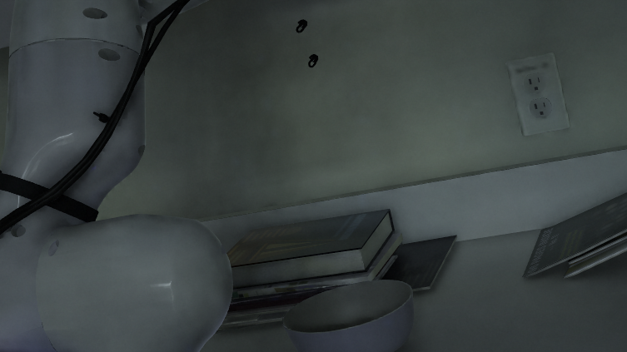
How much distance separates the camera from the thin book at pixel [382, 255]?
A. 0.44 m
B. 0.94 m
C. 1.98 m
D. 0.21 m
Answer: C
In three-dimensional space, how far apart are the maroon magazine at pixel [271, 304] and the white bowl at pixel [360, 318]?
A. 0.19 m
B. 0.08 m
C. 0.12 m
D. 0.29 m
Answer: A
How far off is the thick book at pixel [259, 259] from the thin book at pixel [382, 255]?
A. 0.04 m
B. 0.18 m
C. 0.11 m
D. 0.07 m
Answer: B
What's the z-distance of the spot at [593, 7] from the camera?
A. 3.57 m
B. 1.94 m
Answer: B
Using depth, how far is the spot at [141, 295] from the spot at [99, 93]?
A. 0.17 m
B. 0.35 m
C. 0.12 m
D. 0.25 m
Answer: A
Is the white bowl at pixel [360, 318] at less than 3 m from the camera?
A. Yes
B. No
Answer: A
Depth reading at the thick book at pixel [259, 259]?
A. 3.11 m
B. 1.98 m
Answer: B
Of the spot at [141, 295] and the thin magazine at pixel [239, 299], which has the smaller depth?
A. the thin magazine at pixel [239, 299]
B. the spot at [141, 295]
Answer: B
